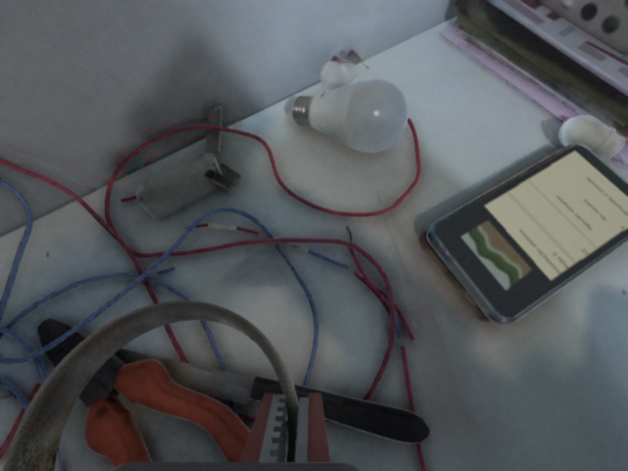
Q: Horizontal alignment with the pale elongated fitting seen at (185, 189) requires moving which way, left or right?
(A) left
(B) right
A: A
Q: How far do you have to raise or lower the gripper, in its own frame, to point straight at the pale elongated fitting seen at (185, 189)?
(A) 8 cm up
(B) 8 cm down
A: A
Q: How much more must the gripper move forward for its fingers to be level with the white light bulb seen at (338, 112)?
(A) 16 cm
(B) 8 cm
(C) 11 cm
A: A
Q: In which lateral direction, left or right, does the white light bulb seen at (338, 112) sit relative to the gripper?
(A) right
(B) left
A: A
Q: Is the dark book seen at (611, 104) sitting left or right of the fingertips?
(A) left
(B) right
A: B
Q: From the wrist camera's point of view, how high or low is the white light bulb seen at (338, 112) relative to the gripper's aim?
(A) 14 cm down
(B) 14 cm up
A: B
